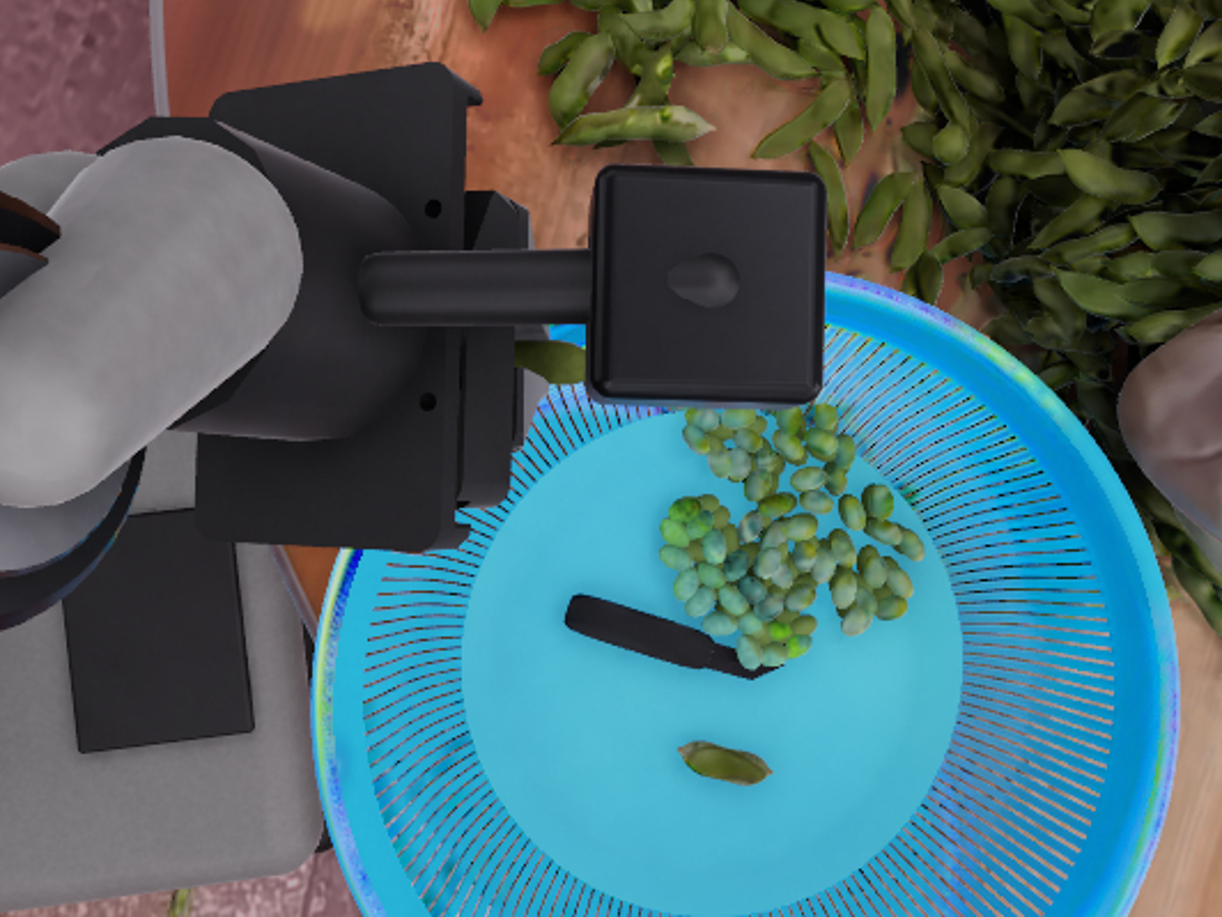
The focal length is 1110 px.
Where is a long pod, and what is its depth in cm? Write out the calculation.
Position in the image: (685, 120)
Edge pixels: (563, 128), (709, 122)
Span in the image = √((709 − 563)² + (128 − 122)²) = 146 px
Actual span ≈ 5.8 cm
Distance from the camera = focal length × actual span / span in the image = 1110 × 5.8 / 146 = 44.1 cm
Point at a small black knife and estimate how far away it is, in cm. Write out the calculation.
Position in the image: (605, 628)
Edge pixels: (567, 609), (769, 672)
Span in the image = √((769 − 567)² + (672 − 609)²) = 212 px
Actual span ≈ 8.5 cm
Distance from the camera = focal length × actual span / span in the image = 1110 × 8.5 / 212 = 44.5 cm
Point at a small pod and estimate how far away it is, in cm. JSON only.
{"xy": [646, 97], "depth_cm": 43.5}
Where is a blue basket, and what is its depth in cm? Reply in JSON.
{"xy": [524, 676], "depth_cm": 44.2}
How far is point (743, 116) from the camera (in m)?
0.45
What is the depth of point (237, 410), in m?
0.20
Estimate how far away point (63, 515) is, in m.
0.14
